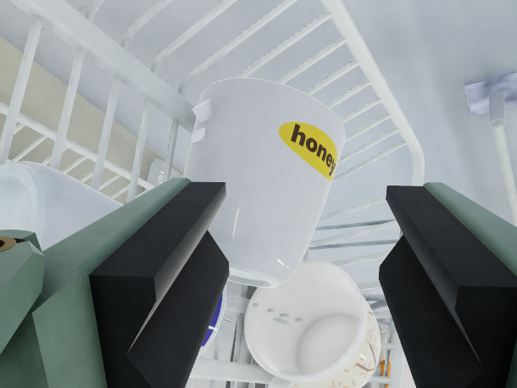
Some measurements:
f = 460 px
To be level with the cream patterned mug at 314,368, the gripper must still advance 20.6 centimetres.
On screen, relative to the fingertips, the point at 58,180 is higher.
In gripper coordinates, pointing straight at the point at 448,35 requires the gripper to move up.
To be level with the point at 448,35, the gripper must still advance 41.6 centimetres.
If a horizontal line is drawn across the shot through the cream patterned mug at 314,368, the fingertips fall above it.
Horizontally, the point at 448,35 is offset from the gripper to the right.
